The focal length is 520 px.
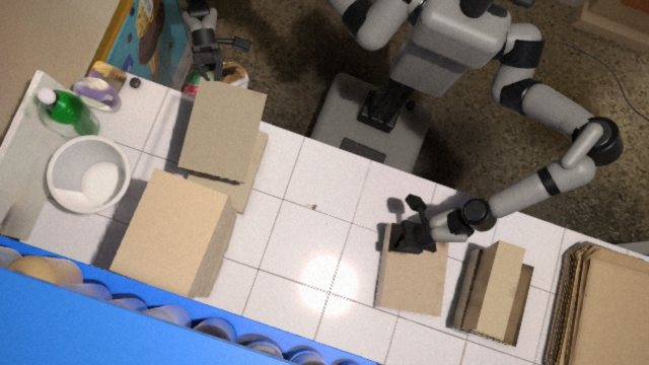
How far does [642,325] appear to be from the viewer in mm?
1423

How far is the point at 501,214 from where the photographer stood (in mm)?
1137

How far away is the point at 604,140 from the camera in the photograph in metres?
1.048

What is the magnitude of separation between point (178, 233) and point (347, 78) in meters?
1.433

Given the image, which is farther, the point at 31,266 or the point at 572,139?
the point at 572,139

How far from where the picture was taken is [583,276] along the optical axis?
1417 millimetres

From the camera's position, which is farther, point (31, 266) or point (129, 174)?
point (129, 174)

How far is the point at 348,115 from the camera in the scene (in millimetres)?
2281

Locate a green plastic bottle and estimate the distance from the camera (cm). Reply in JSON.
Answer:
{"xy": [72, 126], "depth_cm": 124.1}

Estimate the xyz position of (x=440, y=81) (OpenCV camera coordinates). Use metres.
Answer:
(0.316, -0.274, 1.425)

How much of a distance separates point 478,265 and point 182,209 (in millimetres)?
805

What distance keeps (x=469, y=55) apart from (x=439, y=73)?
0.630ft

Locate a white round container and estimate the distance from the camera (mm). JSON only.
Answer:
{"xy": [88, 168], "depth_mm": 1386}

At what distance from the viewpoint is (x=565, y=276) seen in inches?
58.24

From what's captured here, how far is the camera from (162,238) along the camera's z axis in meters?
1.050

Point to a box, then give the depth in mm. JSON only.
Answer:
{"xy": [220, 117], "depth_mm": 1245}

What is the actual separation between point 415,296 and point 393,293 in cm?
5.7

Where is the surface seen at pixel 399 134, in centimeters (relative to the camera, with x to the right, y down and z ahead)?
(32.6, -21.1, 229.3)

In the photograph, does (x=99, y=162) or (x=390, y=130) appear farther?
(x=390, y=130)

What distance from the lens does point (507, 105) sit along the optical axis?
1.244 meters
